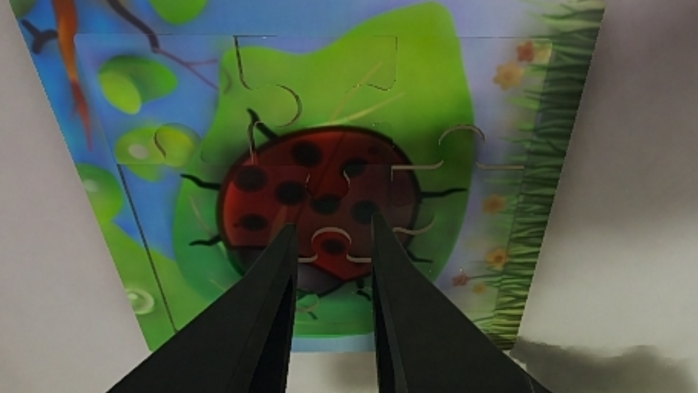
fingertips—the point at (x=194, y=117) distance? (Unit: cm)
~5.3 cm.
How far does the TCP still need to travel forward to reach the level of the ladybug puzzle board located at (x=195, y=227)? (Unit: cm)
~1.7 cm.
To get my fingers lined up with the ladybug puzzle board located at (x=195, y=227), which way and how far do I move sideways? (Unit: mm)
Left by 48 mm.
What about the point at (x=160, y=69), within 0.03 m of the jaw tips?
No.
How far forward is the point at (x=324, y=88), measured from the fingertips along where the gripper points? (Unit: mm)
~16 mm.
